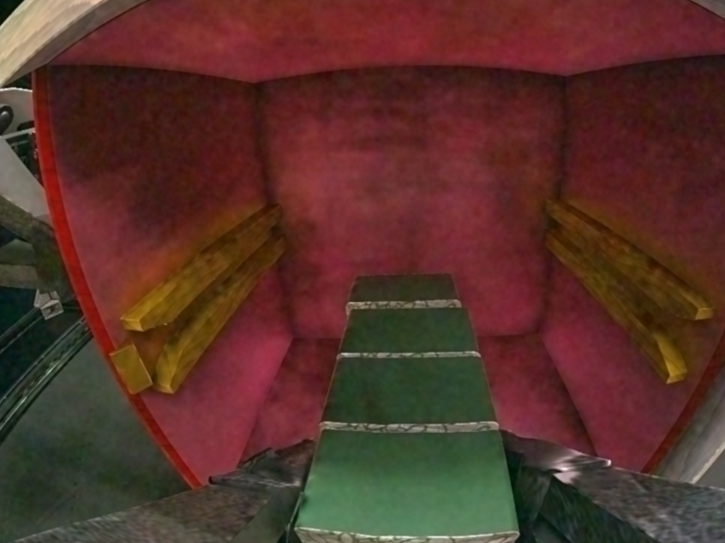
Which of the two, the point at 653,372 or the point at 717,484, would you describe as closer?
the point at 653,372

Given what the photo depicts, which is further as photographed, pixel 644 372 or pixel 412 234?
pixel 412 234

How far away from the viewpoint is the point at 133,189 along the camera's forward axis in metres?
0.07

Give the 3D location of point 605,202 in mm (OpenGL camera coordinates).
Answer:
(85, 25, -96)

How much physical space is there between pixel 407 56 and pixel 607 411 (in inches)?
5.72

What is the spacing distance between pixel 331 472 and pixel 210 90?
0.12m

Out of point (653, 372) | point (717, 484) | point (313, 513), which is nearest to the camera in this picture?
point (313, 513)

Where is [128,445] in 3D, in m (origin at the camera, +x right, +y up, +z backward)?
(-0.172, -0.122, -0.182)

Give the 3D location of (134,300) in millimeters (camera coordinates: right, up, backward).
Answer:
(-56, -6, -70)

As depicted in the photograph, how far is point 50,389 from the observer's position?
22.4cm

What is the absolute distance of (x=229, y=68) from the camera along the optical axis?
93 millimetres

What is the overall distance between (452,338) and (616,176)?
0.08 m

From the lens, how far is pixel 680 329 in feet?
0.19

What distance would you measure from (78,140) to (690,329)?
14.5 centimetres

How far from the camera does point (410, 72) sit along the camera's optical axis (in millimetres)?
121

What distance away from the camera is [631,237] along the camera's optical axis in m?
0.08

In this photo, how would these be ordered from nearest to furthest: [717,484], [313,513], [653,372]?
[313,513] < [653,372] < [717,484]

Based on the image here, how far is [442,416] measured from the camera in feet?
0.20

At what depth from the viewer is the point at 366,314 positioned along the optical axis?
0.320 feet

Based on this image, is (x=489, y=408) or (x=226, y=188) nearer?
(x=489, y=408)

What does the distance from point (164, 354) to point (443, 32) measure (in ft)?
0.36

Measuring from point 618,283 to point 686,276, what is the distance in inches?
1.32

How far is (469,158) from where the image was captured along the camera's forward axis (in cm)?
13.4
